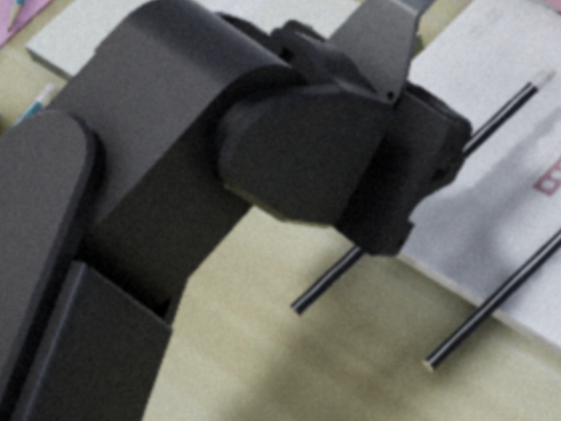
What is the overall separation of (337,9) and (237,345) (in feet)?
0.727

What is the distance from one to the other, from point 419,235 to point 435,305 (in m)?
0.038

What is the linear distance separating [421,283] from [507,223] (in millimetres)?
54

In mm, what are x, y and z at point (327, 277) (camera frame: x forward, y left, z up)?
(568, -22, -32)

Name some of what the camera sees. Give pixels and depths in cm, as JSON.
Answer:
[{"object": "black pencil", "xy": [507, 111], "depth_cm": 59.7}]

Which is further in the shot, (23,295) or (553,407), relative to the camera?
(553,407)

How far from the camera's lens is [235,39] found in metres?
0.432

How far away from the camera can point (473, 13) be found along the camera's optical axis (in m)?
0.687

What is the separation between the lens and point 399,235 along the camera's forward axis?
0.493 m

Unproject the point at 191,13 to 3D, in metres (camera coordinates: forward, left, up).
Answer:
(0.443, 0.032, 0.072)

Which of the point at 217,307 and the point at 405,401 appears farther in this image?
the point at 217,307

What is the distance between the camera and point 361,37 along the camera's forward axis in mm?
504

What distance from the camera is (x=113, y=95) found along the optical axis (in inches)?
16.89

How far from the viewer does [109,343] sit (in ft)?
1.350

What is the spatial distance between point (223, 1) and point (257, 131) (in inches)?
13.34

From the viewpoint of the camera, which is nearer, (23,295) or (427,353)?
(23,295)

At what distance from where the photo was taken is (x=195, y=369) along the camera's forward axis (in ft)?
2.002

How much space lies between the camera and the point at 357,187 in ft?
1.641
